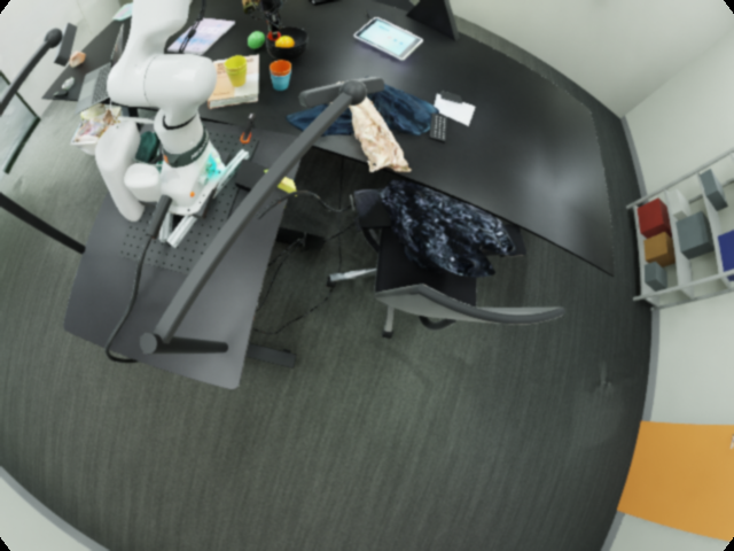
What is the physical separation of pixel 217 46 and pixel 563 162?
5.540 feet

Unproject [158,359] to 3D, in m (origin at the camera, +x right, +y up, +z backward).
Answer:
(-0.537, -0.217, -0.656)

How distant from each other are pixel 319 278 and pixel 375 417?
781 mm

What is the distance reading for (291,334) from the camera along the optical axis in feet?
4.941

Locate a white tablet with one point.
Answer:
(389, 35)

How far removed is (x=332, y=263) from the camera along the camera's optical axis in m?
1.633

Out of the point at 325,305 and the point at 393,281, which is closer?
the point at 393,281

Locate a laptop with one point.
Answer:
[90,94]

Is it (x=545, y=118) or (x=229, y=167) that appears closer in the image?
(x=229, y=167)

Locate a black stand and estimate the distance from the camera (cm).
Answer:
(439,9), 115.8 cm

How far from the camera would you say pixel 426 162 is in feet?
3.378

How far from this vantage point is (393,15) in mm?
1259

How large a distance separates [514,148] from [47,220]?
282.2cm

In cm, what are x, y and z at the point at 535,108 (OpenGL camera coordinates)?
(86.8, 86.2, -128.1)

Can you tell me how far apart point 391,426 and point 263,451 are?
67.9 centimetres

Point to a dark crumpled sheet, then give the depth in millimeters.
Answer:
[436, 233], 989 millimeters

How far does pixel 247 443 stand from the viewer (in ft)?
4.348

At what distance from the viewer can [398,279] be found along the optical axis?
1.197 metres

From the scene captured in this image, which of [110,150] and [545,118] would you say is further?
[545,118]

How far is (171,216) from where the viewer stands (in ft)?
2.398

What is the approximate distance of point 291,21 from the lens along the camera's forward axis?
110.9 centimetres

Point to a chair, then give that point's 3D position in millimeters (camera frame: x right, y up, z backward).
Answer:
(392, 287), at (99, -46, -1184)

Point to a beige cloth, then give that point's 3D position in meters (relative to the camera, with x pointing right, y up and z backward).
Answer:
(373, 131), at (0.021, 0.478, -0.956)
